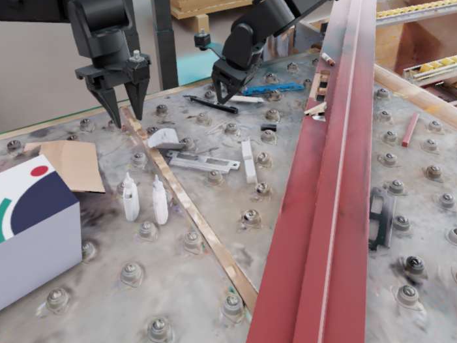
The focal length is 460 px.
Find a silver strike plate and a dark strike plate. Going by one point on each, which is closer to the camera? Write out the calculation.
Silver strike plate: at (176, 161), depth ~ 85.1 cm
Dark strike plate: at (381, 239), depth ~ 68.5 cm
Depths: 68.5 < 85.1
Answer: dark strike plate
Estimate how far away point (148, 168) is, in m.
0.84
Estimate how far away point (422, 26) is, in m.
2.07
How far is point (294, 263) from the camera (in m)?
0.61
